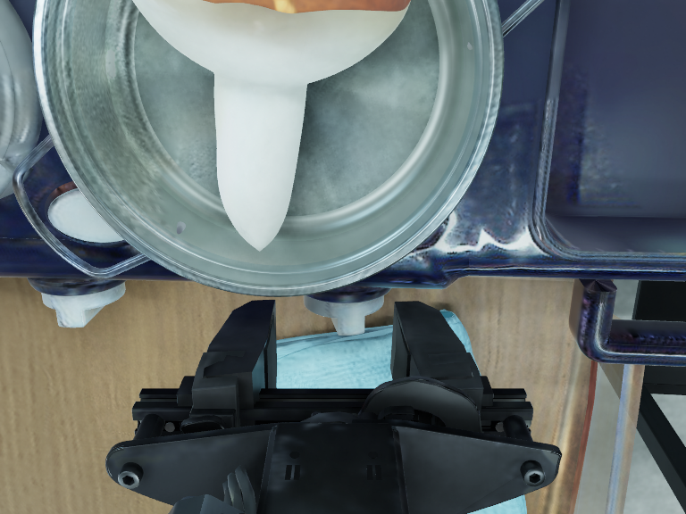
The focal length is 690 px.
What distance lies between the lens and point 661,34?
0.211 metres

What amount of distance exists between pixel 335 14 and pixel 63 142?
6.8 cm

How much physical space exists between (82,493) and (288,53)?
0.241 metres

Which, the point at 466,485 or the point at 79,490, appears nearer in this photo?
the point at 466,485

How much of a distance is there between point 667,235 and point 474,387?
0.090 meters

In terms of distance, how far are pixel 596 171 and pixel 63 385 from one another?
0.220 meters

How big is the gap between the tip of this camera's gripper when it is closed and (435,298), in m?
0.056

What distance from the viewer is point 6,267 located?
0.718 ft

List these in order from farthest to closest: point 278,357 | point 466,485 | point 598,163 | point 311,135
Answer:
point 278,357, point 598,163, point 311,135, point 466,485

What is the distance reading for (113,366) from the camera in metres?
0.279

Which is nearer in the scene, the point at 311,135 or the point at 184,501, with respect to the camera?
the point at 184,501

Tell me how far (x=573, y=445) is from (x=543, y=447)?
13.1 cm

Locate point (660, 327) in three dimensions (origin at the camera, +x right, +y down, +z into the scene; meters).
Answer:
(0.102, 0.023, 0.222)

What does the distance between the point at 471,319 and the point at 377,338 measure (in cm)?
3.6

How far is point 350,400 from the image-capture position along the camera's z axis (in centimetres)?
18.1

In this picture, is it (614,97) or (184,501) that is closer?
(184,501)

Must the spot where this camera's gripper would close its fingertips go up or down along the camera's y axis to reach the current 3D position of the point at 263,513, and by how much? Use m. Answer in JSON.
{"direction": "down", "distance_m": 0.022}

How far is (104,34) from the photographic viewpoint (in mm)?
171

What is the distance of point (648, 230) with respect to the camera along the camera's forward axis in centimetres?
21.7

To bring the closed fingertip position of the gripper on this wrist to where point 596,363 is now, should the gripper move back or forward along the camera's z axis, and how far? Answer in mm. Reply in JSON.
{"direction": "forward", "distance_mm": 46}

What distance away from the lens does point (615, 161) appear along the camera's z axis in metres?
0.223

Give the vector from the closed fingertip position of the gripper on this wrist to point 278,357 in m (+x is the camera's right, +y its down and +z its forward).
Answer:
(-0.023, 0.013, 0.050)

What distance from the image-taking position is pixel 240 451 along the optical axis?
0.158m

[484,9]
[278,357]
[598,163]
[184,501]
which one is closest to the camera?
[184,501]

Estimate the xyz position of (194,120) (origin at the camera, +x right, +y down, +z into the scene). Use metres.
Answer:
(-0.039, -0.036, 0.183)

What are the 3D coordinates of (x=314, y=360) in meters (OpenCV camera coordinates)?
(-0.011, 0.039, 0.264)

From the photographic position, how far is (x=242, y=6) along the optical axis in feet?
0.434
